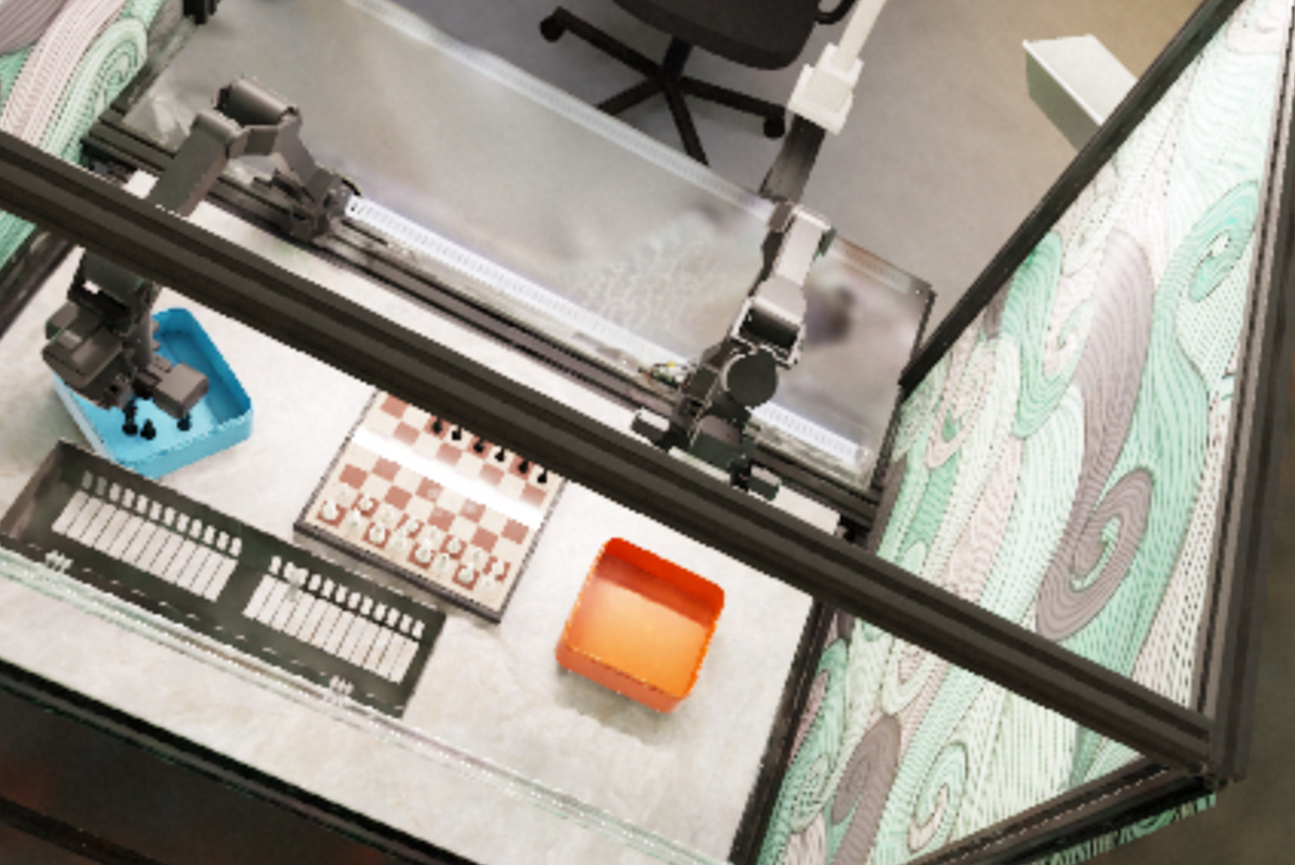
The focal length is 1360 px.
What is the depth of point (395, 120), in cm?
205.6
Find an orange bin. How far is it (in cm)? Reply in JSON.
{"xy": [661, 637], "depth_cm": 183.8}
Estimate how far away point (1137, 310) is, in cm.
139.4
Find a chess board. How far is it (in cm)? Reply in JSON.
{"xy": [432, 493], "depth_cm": 179.6}
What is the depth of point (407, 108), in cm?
207.3
